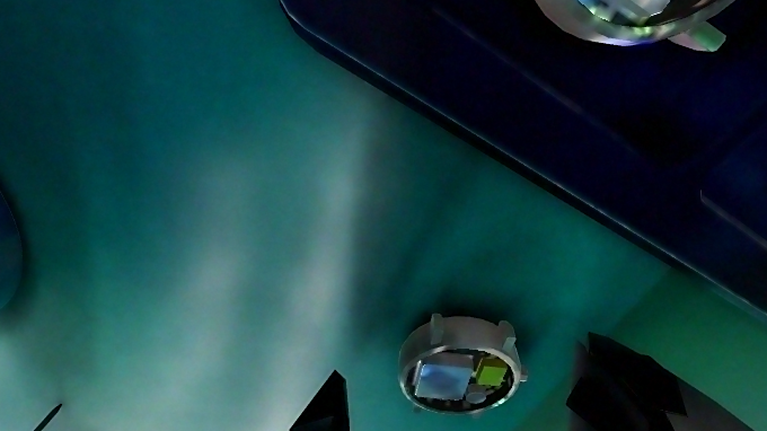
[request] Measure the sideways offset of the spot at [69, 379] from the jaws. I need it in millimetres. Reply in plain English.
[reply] Relative to the jaws, the side-to-side position of the spot at [69, 379] is 132 mm to the left.
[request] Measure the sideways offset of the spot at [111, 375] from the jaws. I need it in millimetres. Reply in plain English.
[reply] Relative to the jaws, the side-to-side position of the spot at [111, 375] is 117 mm to the left.
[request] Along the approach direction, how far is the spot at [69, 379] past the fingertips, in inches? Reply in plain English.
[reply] Depth-wise, along the approach, the spot at [69, 379] lies in front of the fingers by 0.5 in.
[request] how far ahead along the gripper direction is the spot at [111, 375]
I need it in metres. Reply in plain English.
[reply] Counting only the direction the gripper points, the spot at [111, 375] is ahead of the jaw tips by 0.013 m.
